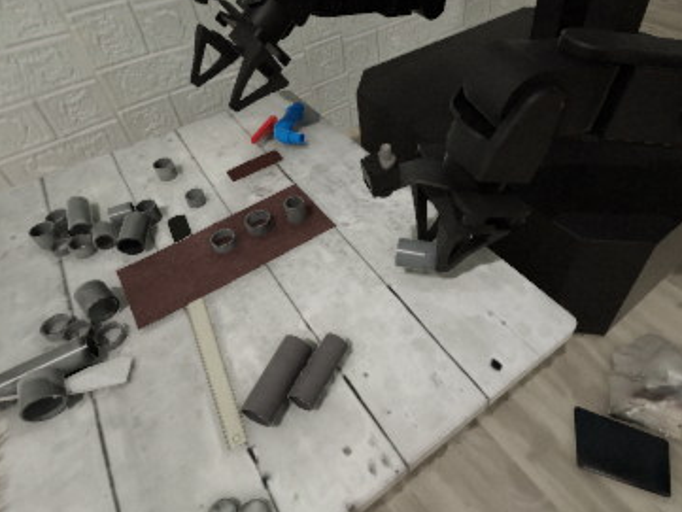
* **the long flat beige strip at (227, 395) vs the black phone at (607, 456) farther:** the black phone
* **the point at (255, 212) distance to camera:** 54 cm
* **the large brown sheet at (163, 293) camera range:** 50 cm
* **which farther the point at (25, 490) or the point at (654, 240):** the point at (654, 240)
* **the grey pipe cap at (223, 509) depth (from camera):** 35 cm
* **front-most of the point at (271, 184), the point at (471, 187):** the point at (471, 187)
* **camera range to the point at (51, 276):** 54 cm
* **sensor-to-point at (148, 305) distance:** 49 cm
